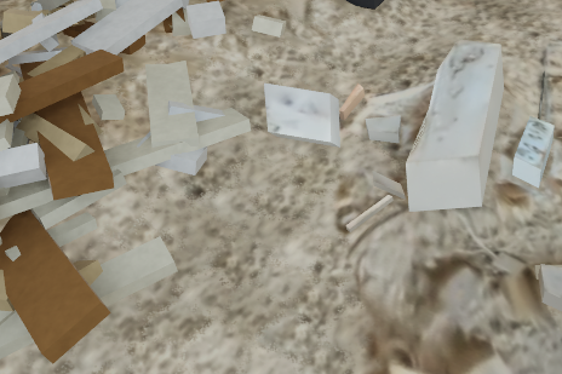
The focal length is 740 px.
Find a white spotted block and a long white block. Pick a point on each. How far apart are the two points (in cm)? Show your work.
White spotted block: at (534, 159), depth ≈ 154.2 cm
Long white block: at (453, 159), depth ≈ 149.1 cm
Offset across the image ≈ 18.3 cm
Depth offset = 154.2 − 149.1 = 5.1 cm
Distance = √(offset across the image² + depth offset²) = √(18.3² + 5.1²) = 19.0 cm
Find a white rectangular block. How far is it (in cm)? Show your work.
Position in the image: (302, 125)
Edge pixels: (266, 109), (338, 121)
Apparent span = √((338 − 266)² + (121 − 109)²) = 73 px
True span ≈ 17.1 cm
Distance from the camera = focal length × true span ÷ apparent span = 740 × 17.1 ÷ 73 = 173.3 cm
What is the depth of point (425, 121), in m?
1.57
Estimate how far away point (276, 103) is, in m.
1.73
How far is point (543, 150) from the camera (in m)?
1.56
